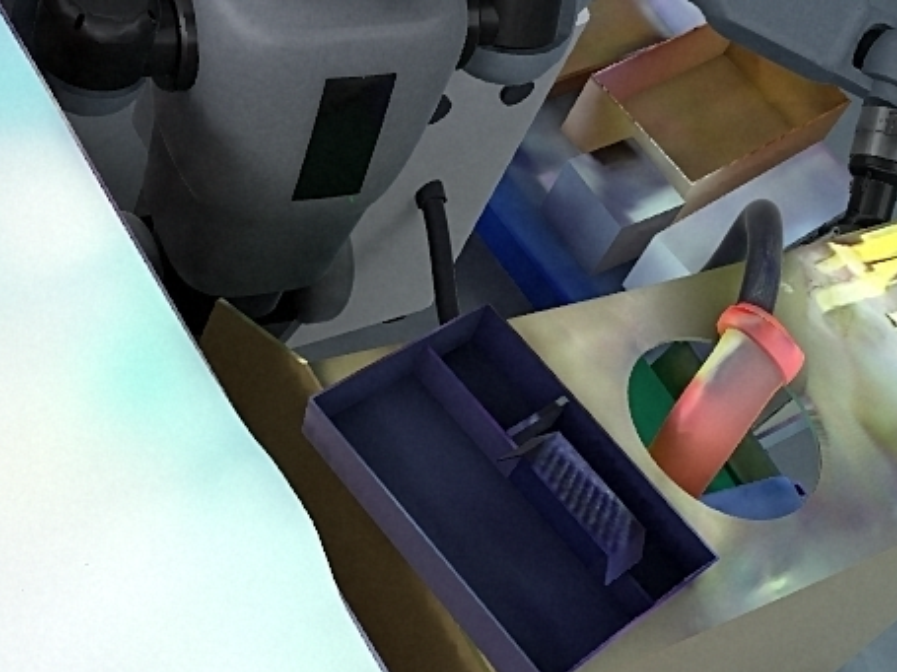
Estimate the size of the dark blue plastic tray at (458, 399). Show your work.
True size: about 27.1 cm
Edge pixels: (393, 351), (622, 632)
Size in the image = sqrt((622 - 393)^2 + (632 - 351)^2) = 362 px
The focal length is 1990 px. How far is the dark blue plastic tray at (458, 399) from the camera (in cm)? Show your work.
Distance = focal length * true size / size in the image = 1990 * 27.1 / 362 = 149.0 cm
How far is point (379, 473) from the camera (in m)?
1.47
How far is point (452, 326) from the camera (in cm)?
151.9
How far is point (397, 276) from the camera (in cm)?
303.2
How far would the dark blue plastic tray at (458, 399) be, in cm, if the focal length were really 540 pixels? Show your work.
Distance = focal length * true size / size in the image = 540 * 27.1 / 362 = 40.4 cm
